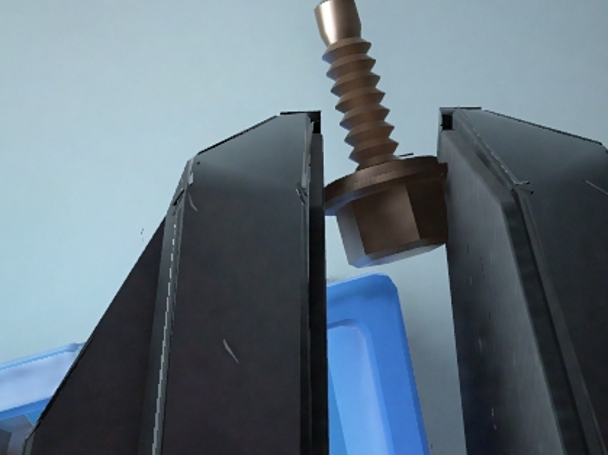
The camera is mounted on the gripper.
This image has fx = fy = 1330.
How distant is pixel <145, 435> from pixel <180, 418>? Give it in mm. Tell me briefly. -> From pixel <180, 418> to pixel <145, 435> it is 8 millimeters.
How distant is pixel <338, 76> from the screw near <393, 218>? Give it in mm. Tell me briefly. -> From the screw near <393, 218> to pixel <338, 76> it is 12 millimeters.
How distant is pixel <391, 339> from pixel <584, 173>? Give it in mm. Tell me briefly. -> From pixel <584, 173> to pixel <391, 339> it is 60 millimeters.
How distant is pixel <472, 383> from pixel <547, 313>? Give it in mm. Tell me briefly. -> From pixel <547, 313> to pixel <472, 383> it is 23 millimeters.
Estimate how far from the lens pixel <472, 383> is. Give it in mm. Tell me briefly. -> In camera coordinates, pixel <472, 383> has a depth of 90 millimeters.
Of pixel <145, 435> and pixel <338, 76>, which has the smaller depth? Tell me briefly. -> Checking pixel <145, 435> against pixel <338, 76>, the one with less depth is pixel <145, 435>.
